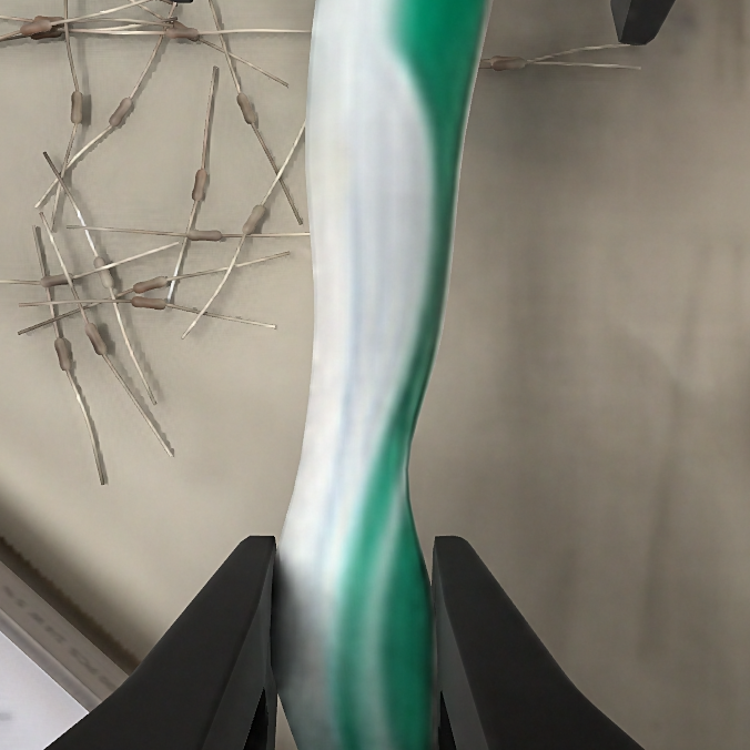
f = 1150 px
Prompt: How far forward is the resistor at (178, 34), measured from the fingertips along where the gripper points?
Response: Approx. 155mm.

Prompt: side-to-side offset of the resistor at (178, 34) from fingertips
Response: Left 40mm.

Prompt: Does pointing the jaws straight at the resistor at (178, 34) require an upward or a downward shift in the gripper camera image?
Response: Up.

